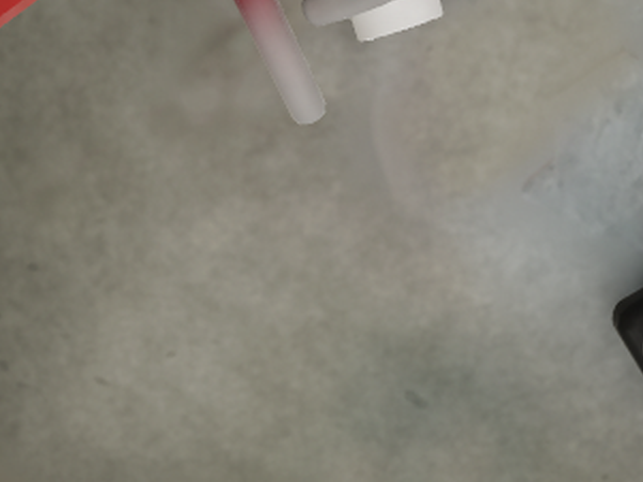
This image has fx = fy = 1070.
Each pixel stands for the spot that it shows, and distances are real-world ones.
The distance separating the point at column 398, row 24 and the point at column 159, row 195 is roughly 0.3 meters.
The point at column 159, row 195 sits 1.2 meters from the camera.
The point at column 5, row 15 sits 0.3 meters from the camera.
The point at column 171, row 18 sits 1.2 meters from the camera.
